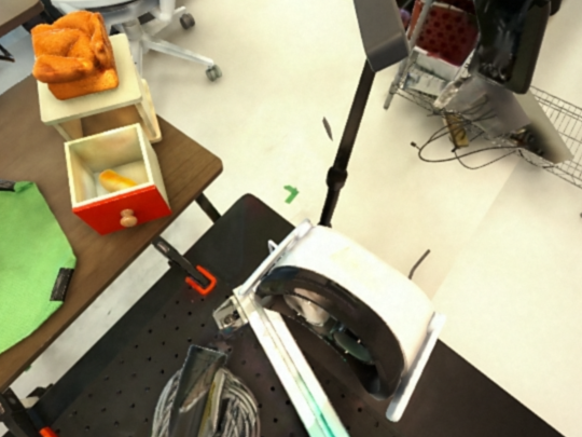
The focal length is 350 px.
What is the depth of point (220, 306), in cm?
47.2
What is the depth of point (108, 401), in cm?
44.5
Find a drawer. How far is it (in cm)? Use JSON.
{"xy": [137, 153], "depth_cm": 59.1}
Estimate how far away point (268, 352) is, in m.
0.43
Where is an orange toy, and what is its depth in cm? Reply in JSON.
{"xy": [64, 52], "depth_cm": 50.2}
